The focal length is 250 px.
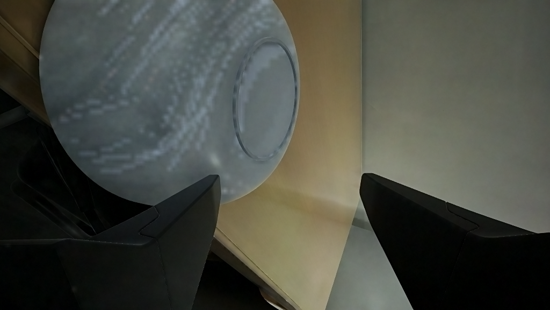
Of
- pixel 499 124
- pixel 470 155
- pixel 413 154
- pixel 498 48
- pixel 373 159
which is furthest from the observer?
pixel 373 159

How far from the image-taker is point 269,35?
13.9 cm

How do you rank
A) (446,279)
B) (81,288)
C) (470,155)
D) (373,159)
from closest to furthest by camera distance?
(81,288) < (446,279) < (470,155) < (373,159)

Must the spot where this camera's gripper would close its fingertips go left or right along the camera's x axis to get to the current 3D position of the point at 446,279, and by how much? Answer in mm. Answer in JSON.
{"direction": "right", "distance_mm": 37}

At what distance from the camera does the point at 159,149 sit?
113 mm

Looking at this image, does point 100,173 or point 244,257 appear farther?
point 244,257

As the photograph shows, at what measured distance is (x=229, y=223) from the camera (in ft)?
0.86

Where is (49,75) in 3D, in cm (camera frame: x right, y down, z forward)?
(-9.8, -3.5, 10.9)

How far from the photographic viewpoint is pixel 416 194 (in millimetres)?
81

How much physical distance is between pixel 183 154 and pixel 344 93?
19.69 inches

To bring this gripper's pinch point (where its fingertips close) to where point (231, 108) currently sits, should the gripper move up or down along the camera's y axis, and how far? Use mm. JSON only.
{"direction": "up", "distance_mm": 36}

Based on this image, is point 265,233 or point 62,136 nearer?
point 62,136

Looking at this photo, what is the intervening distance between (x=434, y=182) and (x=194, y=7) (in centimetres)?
98.6

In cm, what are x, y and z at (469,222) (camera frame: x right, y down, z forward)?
(4.8, 1.7, 6.2)

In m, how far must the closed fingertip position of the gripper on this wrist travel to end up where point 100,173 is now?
0.10

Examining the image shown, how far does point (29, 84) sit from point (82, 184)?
0.15 m

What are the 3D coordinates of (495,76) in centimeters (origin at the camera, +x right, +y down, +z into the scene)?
(47.5, -16.9, 54.1)

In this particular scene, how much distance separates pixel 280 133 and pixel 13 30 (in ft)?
0.45

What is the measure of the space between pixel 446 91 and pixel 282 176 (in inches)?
20.29

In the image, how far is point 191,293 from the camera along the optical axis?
7.6 cm

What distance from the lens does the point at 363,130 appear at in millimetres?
834

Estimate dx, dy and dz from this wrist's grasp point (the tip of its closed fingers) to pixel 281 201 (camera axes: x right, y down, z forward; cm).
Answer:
(0.2, 5.4, 25.9)

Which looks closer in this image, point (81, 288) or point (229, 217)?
point (81, 288)

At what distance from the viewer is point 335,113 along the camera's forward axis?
1.729ft

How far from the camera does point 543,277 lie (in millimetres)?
44

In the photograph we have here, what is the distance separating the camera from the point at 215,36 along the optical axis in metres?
0.11

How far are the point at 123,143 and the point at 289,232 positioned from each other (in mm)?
351
